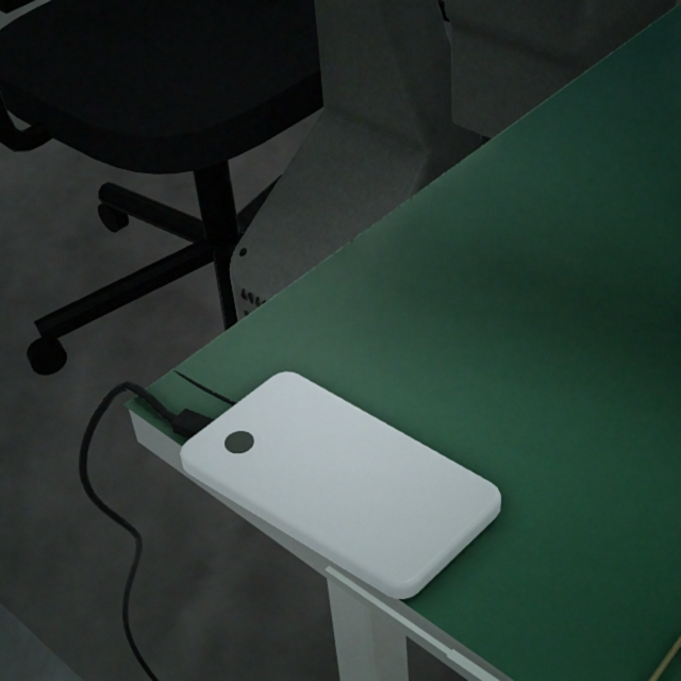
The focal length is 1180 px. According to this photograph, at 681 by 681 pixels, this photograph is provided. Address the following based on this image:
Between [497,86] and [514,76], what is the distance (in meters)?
0.03

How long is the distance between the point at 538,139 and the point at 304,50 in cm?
73.2

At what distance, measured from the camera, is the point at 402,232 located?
0.78 m

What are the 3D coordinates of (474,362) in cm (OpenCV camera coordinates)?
(7.7, 1.3, 68.2)

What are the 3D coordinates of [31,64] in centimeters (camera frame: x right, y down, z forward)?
(-40.6, -36.3, 154.6)

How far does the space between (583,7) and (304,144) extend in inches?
18.38

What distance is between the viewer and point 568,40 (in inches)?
40.95

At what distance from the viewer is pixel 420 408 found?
658 millimetres

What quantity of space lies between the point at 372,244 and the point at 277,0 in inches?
37.77

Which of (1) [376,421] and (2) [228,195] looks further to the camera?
(2) [228,195]

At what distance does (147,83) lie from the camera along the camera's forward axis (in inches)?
58.49

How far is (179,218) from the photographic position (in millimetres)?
1883

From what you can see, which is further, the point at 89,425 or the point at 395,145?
the point at 395,145

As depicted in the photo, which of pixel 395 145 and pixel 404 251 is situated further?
pixel 395 145

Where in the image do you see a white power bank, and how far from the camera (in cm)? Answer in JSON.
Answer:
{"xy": [383, 541], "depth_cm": 57.4}

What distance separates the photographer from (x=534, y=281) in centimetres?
73.3

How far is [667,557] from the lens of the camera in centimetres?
57.0

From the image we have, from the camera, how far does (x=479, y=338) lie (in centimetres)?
69.7
